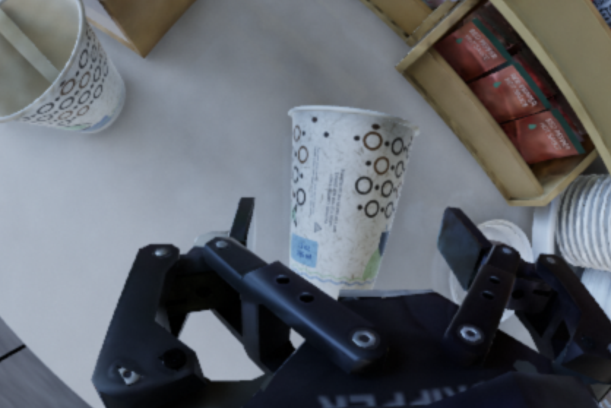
Input: How far left/right must the TCP travel to sit in line with the paper cup at (x=335, y=171) in cm? Leave out the unit. Use signs: + is right.
Output: -0.2
Input: Would you say the spot at (x=405, y=8) is left or right of the gripper?
Output: right
Input: If I'm the end effector, what's the offset to the spot at (x=31, y=78) from my fingertips in cm? Leave out the unit. Positive means right and down and forward.
Output: (-21.6, -7.3, 7.5)
Input: After a 2cm push forward along its pointing axis, is the end effector still shy of the paper cup at (x=335, y=171)? (Y/N)
Output: Y
Input: What distance along the pointing axis separates the jaws from the spot at (x=405, y=8) in cm? Leave out the unit.
Output: 14.0
